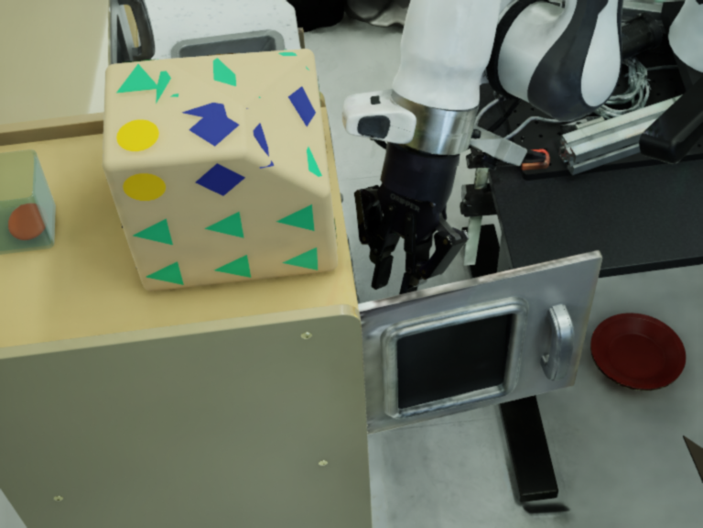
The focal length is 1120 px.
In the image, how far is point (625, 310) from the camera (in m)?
2.199

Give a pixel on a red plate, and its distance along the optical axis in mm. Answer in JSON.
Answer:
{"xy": [626, 360], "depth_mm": 2101}

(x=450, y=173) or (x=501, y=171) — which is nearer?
(x=450, y=173)

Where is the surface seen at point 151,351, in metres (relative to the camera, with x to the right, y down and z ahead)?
(-0.177, 0.077, 0.995)

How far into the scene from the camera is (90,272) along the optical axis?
104.8 centimetres

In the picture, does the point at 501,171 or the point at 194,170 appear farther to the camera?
the point at 501,171

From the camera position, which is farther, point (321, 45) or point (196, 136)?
point (321, 45)

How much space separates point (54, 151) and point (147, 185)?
27.3 centimetres

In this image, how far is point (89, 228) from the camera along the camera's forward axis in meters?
1.079

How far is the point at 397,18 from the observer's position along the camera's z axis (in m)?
2.623

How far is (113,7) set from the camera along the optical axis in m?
1.331

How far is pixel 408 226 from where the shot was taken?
1150 mm

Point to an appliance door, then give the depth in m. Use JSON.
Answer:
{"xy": [524, 308], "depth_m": 1.074}

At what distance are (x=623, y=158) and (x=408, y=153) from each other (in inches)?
19.19

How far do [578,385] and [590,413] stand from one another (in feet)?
0.203

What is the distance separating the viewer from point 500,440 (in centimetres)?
204.4

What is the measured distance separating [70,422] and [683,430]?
1.311 m

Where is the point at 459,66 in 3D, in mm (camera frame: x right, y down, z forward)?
(101, -185, 1054)

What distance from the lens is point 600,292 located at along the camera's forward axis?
2.225 m
